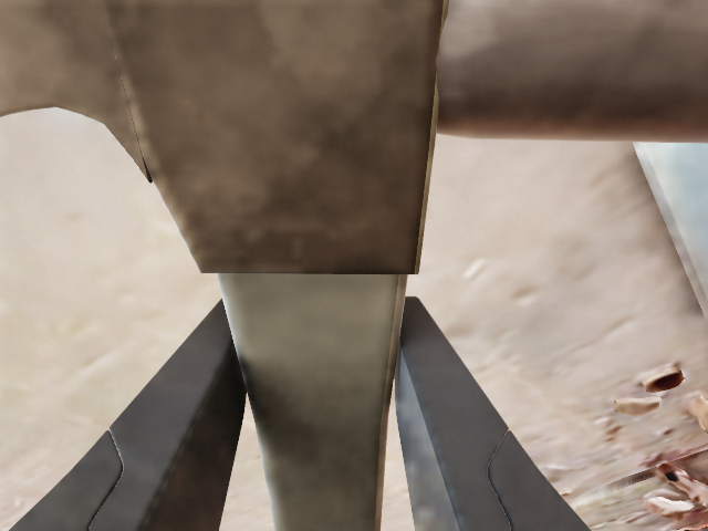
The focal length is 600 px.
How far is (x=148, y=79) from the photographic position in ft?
0.198

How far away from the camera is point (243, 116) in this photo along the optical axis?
64 millimetres

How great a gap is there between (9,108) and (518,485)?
70 mm

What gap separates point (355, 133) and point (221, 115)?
14 mm

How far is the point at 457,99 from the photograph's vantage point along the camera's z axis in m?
0.062

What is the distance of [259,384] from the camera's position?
0.100 m

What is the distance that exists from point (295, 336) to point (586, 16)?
58mm

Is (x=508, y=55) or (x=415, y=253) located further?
(x=415, y=253)

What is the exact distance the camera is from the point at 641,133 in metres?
0.067

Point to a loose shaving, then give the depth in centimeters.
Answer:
[667, 379], 22.1 centimeters

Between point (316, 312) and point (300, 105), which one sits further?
point (316, 312)

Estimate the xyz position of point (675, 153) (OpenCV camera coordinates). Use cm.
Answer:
(8.2, -2.9, 15.4)

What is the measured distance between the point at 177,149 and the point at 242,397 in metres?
0.053

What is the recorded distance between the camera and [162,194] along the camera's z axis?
0.071 meters

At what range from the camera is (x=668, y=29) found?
2.22 inches

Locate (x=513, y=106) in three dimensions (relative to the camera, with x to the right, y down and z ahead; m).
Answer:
(0.016, -0.016, 0.062)

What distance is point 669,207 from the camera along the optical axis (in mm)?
165
